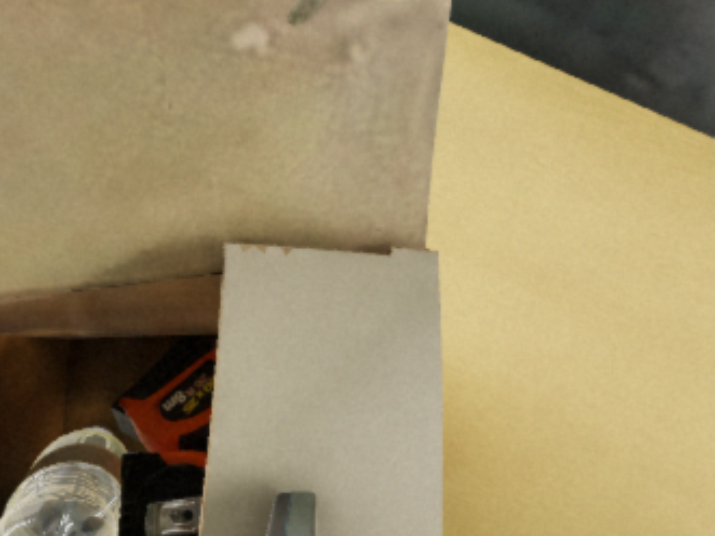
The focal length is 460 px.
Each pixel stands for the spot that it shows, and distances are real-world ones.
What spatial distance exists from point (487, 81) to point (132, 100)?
407 millimetres

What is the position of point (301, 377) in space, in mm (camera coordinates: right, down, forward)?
(-17, 33, 136)

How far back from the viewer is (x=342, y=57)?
12.9cm

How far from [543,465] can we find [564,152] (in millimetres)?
277

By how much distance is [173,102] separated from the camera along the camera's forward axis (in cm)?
12.5

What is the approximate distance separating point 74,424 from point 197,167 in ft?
1.004

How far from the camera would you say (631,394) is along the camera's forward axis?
398 mm

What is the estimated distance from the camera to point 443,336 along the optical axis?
39.5 cm

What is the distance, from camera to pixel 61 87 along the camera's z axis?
0.115 m

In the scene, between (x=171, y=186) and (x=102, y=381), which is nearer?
(x=171, y=186)

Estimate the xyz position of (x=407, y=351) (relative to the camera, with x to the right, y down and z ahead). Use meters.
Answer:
(0.016, 0.028, 0.153)

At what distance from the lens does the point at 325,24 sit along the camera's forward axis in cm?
12.4

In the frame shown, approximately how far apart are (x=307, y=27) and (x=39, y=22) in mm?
65

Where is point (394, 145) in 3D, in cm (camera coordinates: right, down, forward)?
(1.1, -3.8, 14.8)

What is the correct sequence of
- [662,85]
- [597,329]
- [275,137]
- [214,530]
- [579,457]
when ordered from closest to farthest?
[214,530] < [275,137] < [579,457] < [597,329] < [662,85]

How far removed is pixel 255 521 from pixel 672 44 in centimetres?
56.5

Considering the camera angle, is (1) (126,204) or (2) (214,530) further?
(1) (126,204)

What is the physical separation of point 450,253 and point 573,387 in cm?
14.9

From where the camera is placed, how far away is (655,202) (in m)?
0.444

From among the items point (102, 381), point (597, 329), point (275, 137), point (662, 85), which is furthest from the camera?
point (662, 85)

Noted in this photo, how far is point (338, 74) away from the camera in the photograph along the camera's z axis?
132mm

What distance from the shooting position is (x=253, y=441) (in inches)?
4.96
